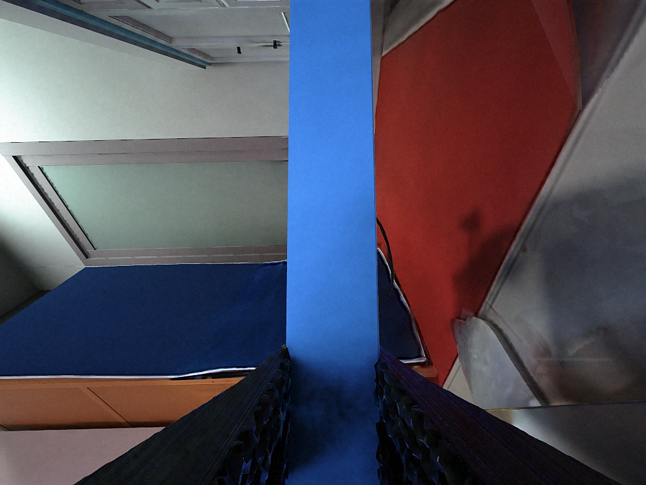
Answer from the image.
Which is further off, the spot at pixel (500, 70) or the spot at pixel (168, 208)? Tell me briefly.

The spot at pixel (168, 208), by depth.

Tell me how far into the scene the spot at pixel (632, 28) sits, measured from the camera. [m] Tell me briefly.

That's 0.207 metres.

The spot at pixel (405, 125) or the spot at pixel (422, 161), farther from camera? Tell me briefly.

The farther one is the spot at pixel (405, 125).

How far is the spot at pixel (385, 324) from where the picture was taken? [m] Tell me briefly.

That's 0.692 metres.

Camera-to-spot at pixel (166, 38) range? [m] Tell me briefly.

Looks like 0.657 metres.

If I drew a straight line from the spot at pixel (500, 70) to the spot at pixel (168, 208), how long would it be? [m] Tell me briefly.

Roughly 1.658 metres in a straight line.

